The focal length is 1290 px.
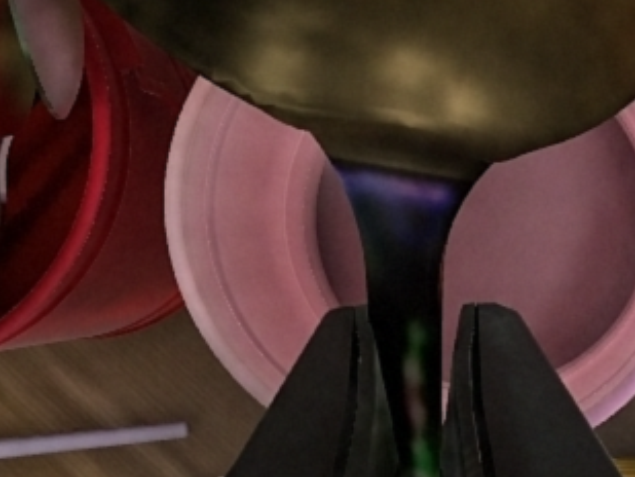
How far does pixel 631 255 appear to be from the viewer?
0.31m

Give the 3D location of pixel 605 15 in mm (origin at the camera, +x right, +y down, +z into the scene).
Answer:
(16, -12, 69)

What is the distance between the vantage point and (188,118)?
22.3 centimetres

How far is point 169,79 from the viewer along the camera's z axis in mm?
278

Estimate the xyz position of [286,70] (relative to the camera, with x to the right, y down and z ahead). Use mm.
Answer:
(-2, -11, 83)

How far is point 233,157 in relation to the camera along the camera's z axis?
9.89 inches

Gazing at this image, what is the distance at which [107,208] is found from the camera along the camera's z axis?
0.24 metres

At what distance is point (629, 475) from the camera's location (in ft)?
0.99

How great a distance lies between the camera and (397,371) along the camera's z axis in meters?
0.10

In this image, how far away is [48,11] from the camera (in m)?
0.18

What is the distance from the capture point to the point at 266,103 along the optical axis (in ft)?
0.28

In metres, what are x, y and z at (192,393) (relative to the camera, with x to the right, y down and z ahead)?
(-0.032, 0.040, 0.340)
